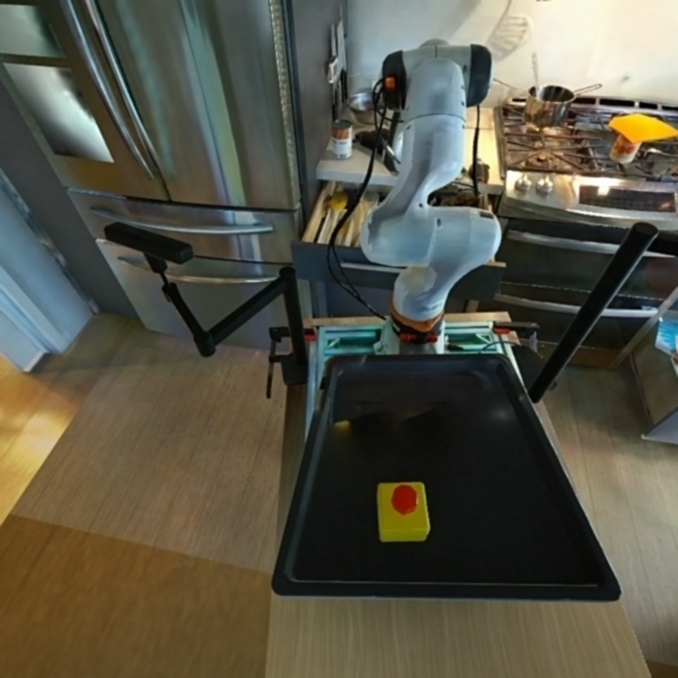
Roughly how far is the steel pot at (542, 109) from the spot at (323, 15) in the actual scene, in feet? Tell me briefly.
The distance is about 2.8 feet.
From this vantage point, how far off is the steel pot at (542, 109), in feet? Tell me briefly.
5.0 feet from the camera.
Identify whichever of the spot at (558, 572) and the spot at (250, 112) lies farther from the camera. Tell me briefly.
The spot at (250, 112), by depth.
